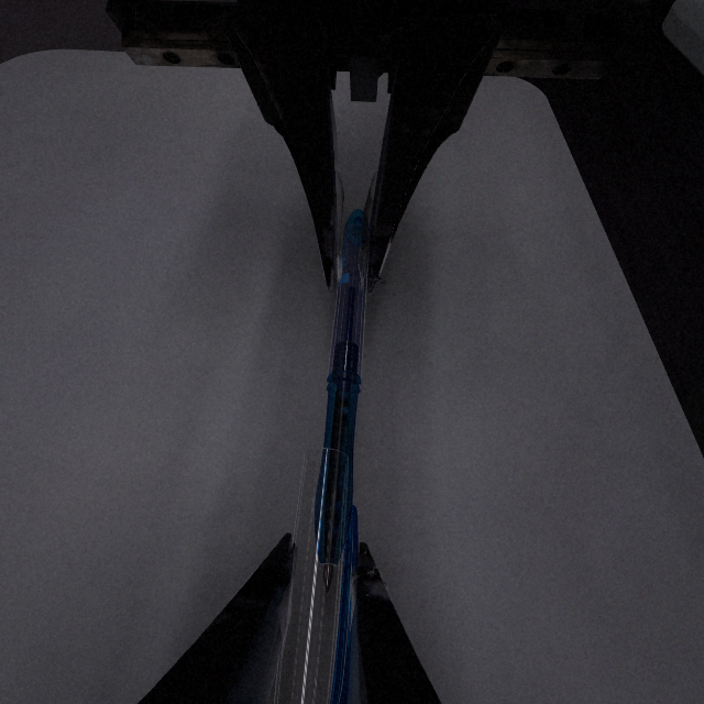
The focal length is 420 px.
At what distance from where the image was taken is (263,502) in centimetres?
15.6

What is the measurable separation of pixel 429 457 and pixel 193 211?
19.7 centimetres

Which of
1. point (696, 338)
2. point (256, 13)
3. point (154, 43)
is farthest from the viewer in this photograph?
point (696, 338)

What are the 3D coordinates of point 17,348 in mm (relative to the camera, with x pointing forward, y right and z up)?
(192, -154, 2)

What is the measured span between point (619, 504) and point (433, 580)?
7.8cm

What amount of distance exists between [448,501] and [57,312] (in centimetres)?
20.1

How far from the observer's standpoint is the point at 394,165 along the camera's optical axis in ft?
0.444

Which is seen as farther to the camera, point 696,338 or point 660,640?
point 696,338

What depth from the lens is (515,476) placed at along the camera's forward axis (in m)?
0.164

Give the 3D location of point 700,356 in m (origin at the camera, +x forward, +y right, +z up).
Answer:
(1.011, 0.844, -0.012)

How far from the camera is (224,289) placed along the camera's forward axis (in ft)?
0.707

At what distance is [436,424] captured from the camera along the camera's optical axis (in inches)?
6.91

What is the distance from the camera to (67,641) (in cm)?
13.0

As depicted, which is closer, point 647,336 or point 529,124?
point 647,336

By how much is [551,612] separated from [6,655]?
0.173m

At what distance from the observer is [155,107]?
320 millimetres

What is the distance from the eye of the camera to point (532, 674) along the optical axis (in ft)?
0.422
